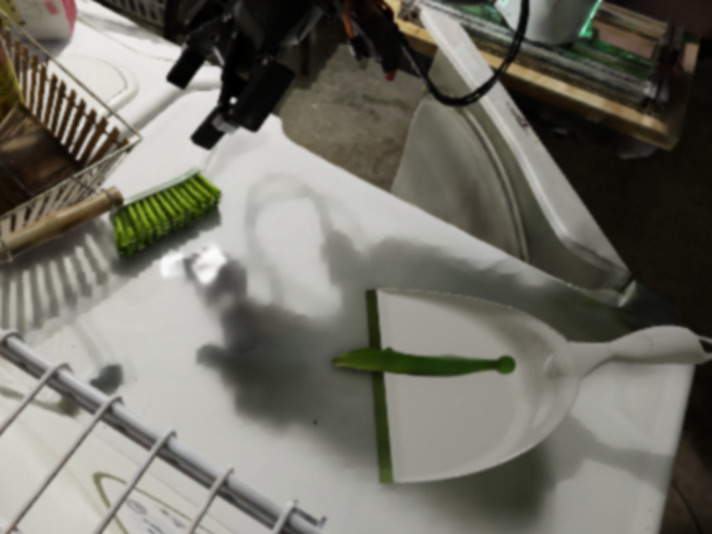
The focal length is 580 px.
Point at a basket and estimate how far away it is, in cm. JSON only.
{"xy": [7, 244], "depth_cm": 44.2}
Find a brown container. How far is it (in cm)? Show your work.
Location: (32, 139)
Edges: (10, 174), (52, 132)
Size in the image = sqrt((52 - 10)^2 + (174 - 132)^2) = 59 px
Physical size: about 5.6 cm
Depth = focal length * physical size / size in the image = 580 * 5.6 / 59 = 55.1 cm
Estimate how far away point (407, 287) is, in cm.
63.5
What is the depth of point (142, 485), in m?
0.460
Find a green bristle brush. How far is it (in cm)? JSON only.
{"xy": [152, 206], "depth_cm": 63.1}
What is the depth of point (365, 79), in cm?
225.8
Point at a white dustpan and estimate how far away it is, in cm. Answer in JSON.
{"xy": [421, 407], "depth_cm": 55.5}
